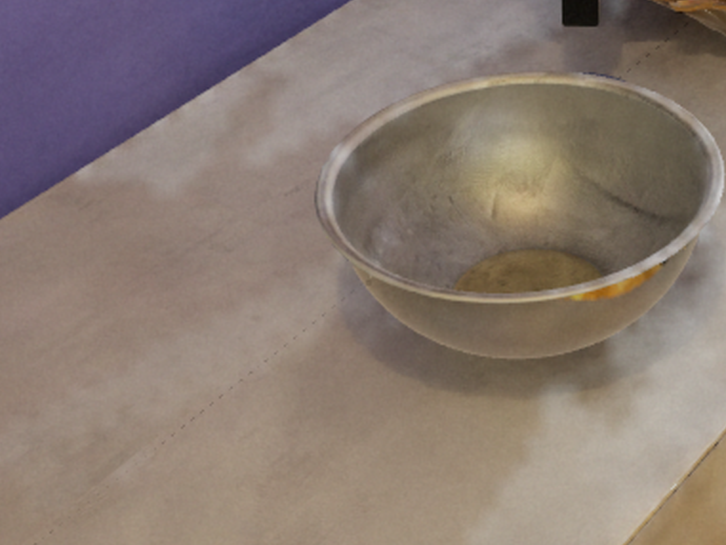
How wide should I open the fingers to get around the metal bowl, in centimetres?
about 18.7 cm
